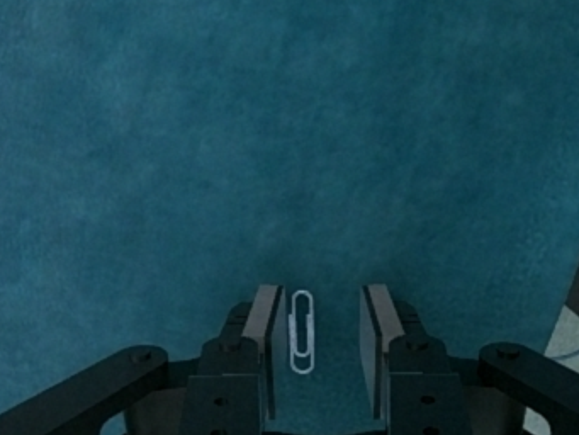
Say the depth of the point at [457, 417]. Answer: The estimated depth of the point at [457, 417] from the camera is 0.078 m.
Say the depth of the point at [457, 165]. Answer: The estimated depth of the point at [457, 165] from the camera is 0.160 m.
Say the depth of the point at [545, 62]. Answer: The estimated depth of the point at [545, 62] from the camera is 0.153 m.
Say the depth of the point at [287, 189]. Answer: The estimated depth of the point at [287, 189] from the camera is 0.164 m.
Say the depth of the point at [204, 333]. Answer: The estimated depth of the point at [204, 333] from the camera is 0.174 m.
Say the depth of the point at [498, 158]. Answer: The estimated depth of the point at [498, 158] from the camera is 0.159 m.
